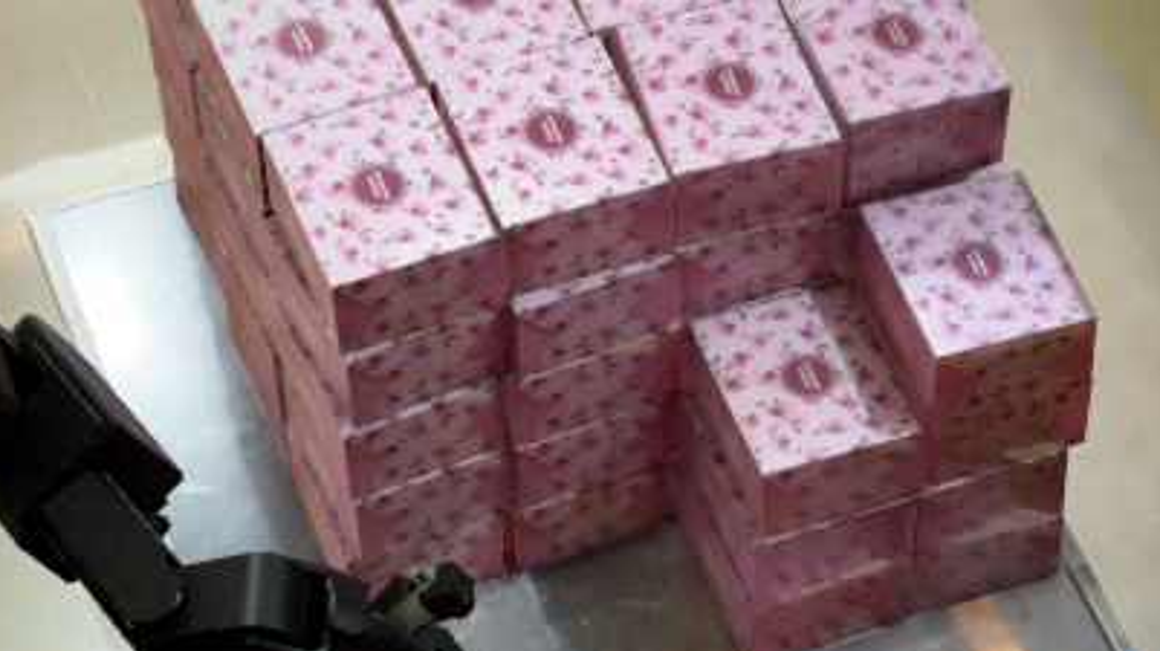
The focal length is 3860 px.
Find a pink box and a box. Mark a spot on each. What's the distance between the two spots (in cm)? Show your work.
Pink box: at (299, 70), depth ≈ 259.3 cm
Box: at (715, 287), depth ≈ 262.4 cm
Difference in the image plane ≈ 31.5 cm
Depth difference = 262.4 - 259.3 = 3.1 cm
Total distance = sqrt(difference in the image plane^2 + depth difference^2) = sqrt(31.5^2 + 3.1^2) = 31.7 cm
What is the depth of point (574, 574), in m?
2.78
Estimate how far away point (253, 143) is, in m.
2.58
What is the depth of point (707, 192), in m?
2.55
